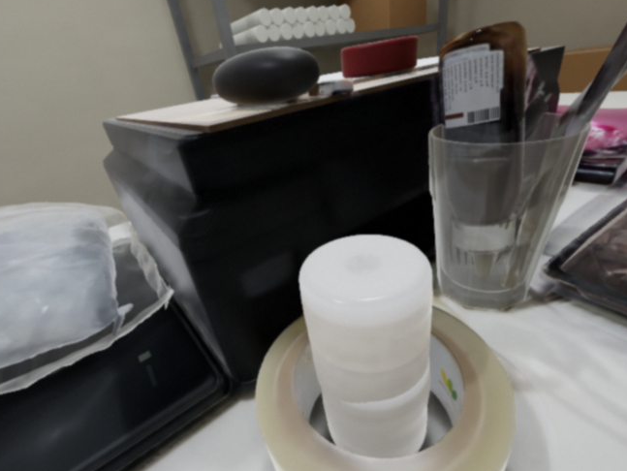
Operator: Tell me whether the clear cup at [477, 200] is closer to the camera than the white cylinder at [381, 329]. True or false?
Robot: false
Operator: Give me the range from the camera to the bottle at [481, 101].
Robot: 0.187 metres
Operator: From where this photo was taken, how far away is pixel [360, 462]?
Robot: 0.112 metres
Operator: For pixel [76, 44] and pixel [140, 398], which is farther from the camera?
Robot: pixel [76, 44]
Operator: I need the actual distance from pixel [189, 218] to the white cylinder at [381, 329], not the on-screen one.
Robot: 0.109 metres
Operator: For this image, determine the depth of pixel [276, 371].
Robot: 0.153 metres
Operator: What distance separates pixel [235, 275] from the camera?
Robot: 0.171 metres
